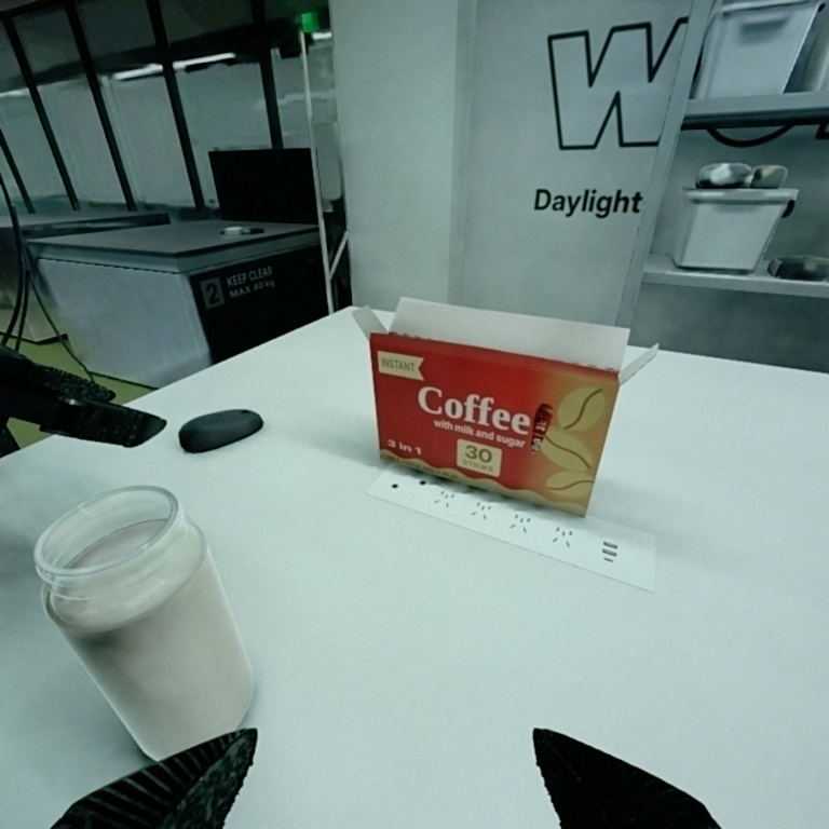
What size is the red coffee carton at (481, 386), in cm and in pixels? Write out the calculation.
True size: about 24.3 cm
Opposite edges: (370, 354), (609, 424)
Size in pixels = sqrt((609 - 370)^2 + (424 - 354)^2) = 249 px
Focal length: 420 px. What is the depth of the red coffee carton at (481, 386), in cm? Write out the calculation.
Depth = focal length * true size / size in pixels = 420 * 24.3 / 249 = 41.0 cm
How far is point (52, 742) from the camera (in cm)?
26.4
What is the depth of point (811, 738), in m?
0.263
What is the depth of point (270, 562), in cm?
38.4
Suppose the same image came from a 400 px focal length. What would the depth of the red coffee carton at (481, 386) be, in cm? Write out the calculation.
Depth = focal length * true size / size in pixels = 400 * 24.3 / 249 = 39.0 cm
